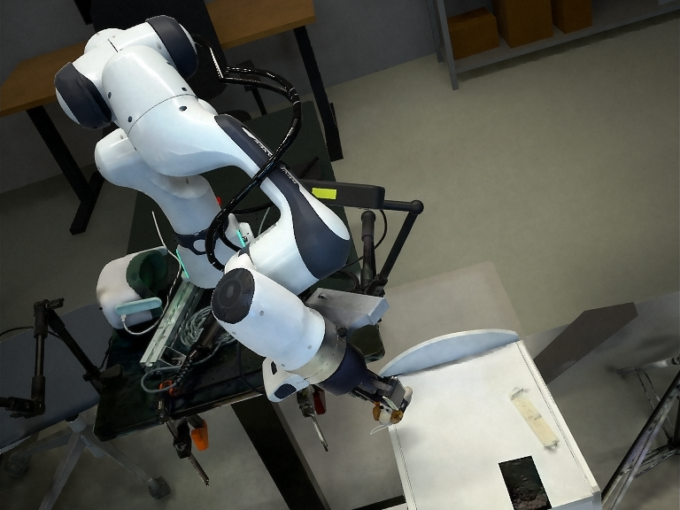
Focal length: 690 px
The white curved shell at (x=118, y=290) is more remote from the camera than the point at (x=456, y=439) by 0.423 metres.
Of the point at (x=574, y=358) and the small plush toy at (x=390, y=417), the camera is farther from the point at (x=574, y=358).
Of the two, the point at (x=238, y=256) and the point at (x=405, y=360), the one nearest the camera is the point at (x=238, y=256).
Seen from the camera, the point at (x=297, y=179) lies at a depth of 0.922 metres.
